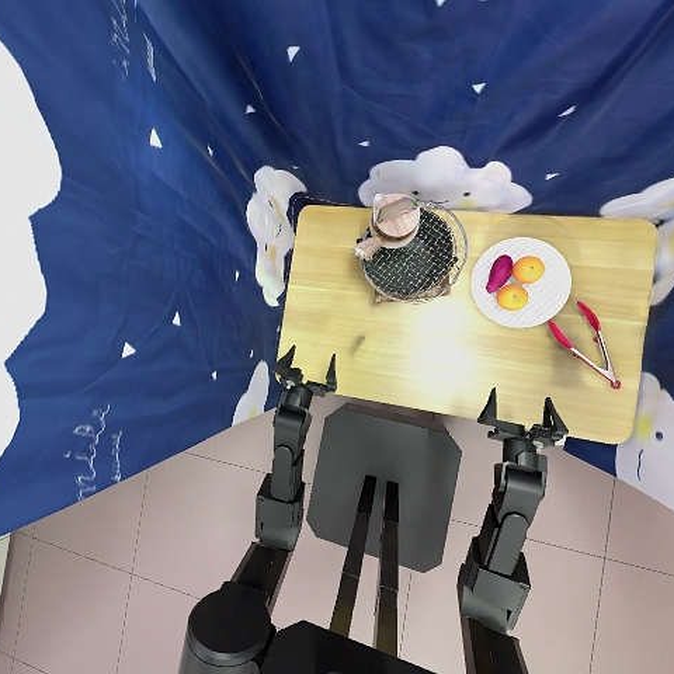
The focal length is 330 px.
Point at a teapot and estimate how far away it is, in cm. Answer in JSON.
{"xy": [375, 243], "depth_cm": 77.7}
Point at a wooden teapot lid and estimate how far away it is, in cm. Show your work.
Position in the image: (405, 212)
Endpoints: (397, 193), (397, 238)
Apparent span = 238 - 193 = 45 px
Physical span: about 10.0 cm
Distance from the camera = focal length * physical span / apparent span = 330 * 10.0 / 45 = 73.3 cm
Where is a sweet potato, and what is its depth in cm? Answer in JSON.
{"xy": [503, 264], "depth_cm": 88.9}
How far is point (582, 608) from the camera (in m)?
1.477
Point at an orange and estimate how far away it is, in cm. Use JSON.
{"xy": [531, 264], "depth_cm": 86.8}
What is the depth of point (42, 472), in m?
0.390
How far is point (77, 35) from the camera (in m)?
0.384
